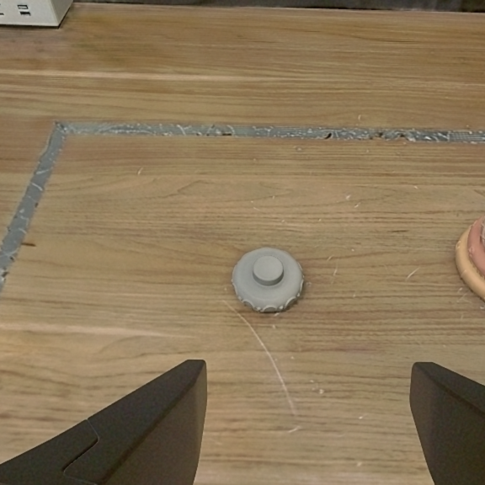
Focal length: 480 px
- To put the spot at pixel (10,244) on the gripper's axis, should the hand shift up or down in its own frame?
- Down.
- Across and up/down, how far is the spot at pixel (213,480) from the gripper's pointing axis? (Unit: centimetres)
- Left: 4.7 centimetres and down: 17.7 centimetres.
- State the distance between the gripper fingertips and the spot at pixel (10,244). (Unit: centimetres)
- 42.1 centimetres.
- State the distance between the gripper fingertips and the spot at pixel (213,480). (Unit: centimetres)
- 26.5 centimetres.
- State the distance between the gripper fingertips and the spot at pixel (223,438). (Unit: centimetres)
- 26.9 centimetres.
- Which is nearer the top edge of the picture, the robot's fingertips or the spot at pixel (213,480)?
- The robot's fingertips.
